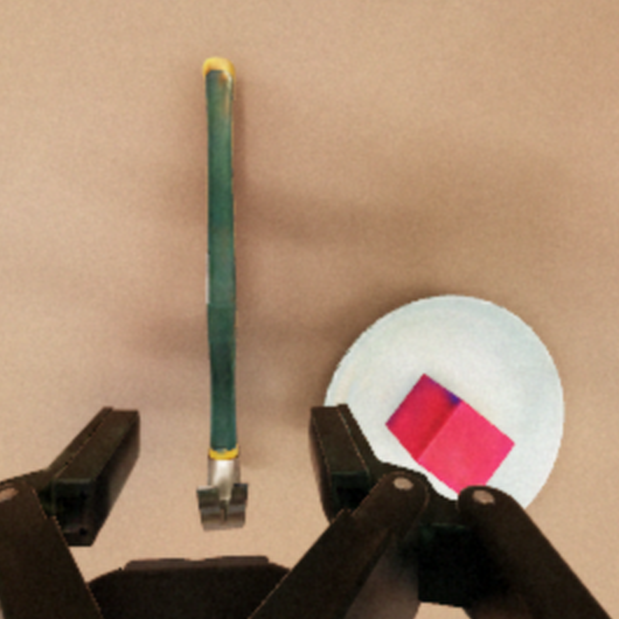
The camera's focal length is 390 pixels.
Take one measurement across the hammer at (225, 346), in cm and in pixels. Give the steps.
Actual span ≈ 26.9 cm
Endpoints: (222, 529), (230, 61)
Span in pixels = √((230 - 222)² + (529 - 61)²) = 468 px
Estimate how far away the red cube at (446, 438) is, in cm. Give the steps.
Actual span ≈ 4.9 cm
Endpoints: (423, 469), (471, 407)
Span in pixels = √((471 - 423)² + (469 - 407)²) = 78 px
Distance = focal length × actual span / span in pixels = 390 × 4.9 / 78 = 24.5 cm
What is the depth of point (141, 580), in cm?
7.6
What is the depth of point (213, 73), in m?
0.238
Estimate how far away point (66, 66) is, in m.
0.256
